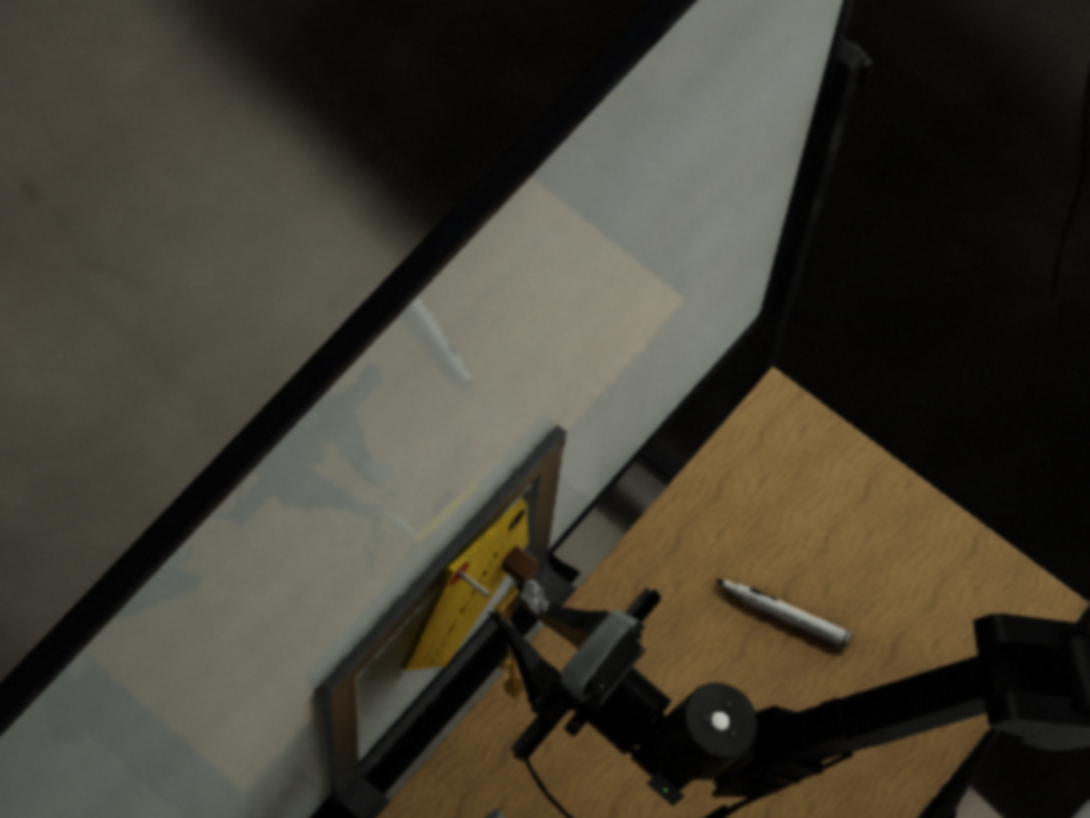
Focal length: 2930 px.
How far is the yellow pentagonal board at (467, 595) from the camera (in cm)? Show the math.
True size ≈ 15.6 cm
Endpoints: (401, 662), (528, 535)
Size in the image = sqrt((528 - 401)^2 + (662 - 535)^2) = 180 px
Depth = focal length * true size / size in the image = 2930 * 15.6 / 180 = 253.9 cm
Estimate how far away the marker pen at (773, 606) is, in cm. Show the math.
True size ≈ 13.0 cm
Endpoints: (715, 580), (848, 641)
Size in the image = sqrt((848 - 715)^2 + (641 - 580)^2) = 146 px
Depth = focal length * true size / size in the image = 2930 * 13.0 / 146 = 260.9 cm
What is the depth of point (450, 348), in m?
1.978
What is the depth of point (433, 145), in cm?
361.2
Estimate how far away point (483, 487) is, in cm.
232.0
